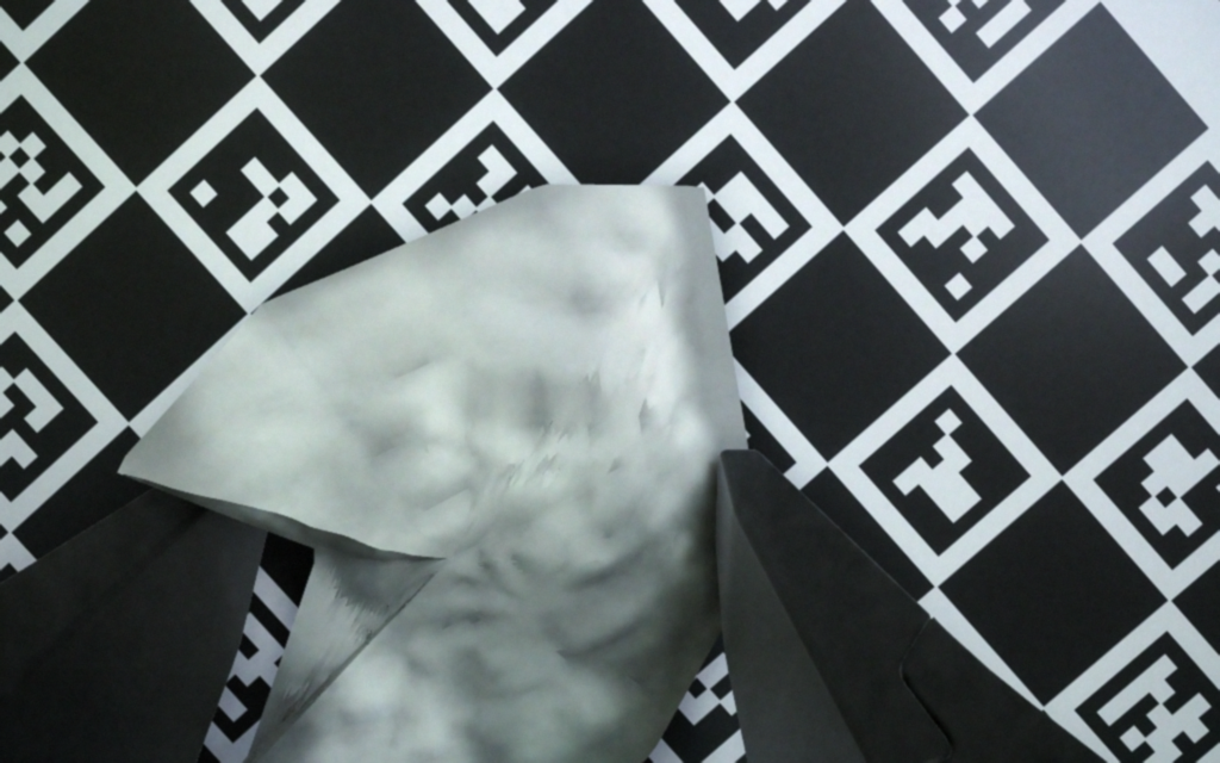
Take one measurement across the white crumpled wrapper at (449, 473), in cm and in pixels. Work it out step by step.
Physical size ≈ 5.8 cm
Opposite edges: (118, 473), (716, 473)
Apparent size = 716 - 118 = 598 px
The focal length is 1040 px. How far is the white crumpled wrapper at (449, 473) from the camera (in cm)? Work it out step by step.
Depth = focal length × physical size / apparent size = 1040 × 5.8 / 598 = 10.1 cm
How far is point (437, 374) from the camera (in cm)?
10.8
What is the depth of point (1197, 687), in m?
0.13
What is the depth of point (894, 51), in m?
0.12
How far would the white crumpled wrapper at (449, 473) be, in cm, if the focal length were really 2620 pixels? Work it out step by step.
Depth = focal length × physical size / apparent size = 2620 × 5.8 / 598 = 25.4 cm
